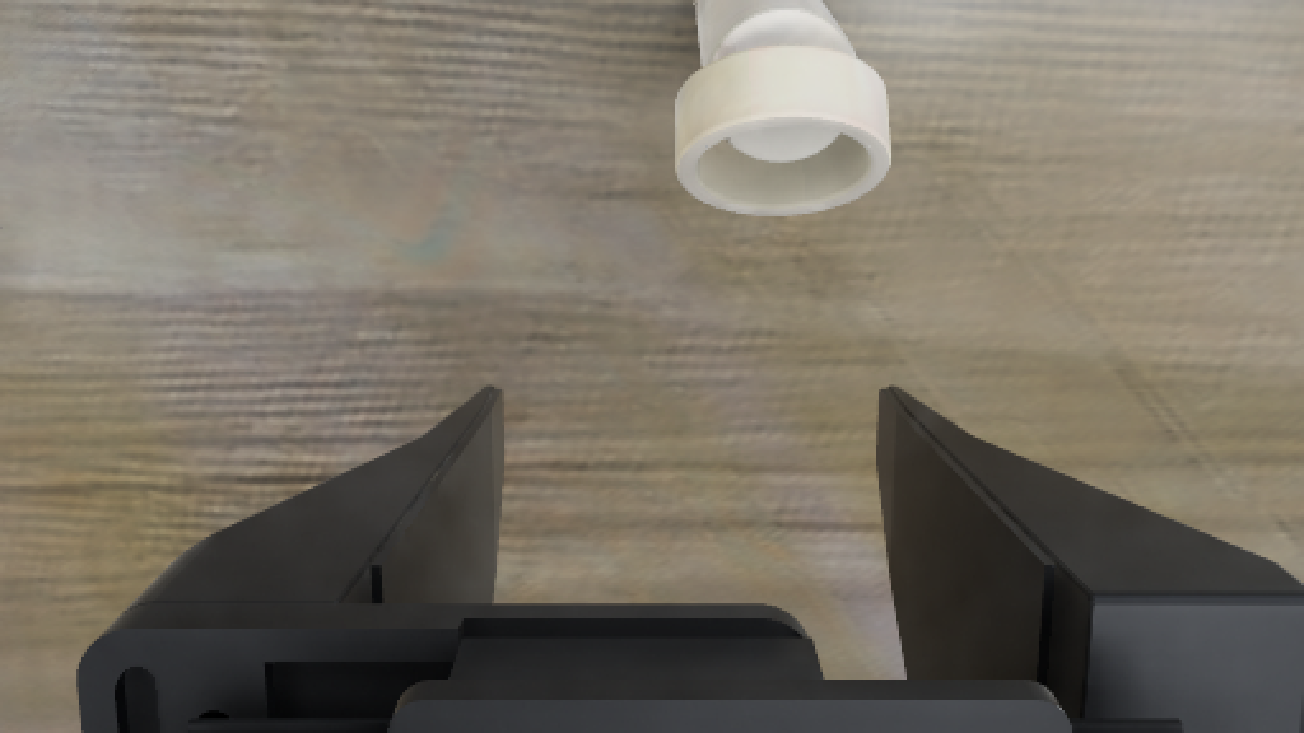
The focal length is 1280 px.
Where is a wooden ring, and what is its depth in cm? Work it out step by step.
Position in the image: (716, 90)
Endpoints: (675, 129), (888, 129)
Span in the image = 888 − 675 = 213 px
Physical span ≈ 3.8 cm
Depth = focal length × physical span ÷ span in the image = 1280 × 3.8 ÷ 213 = 22.8 cm
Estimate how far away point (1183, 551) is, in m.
0.121
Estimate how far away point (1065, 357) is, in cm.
35.9
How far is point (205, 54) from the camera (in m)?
0.323
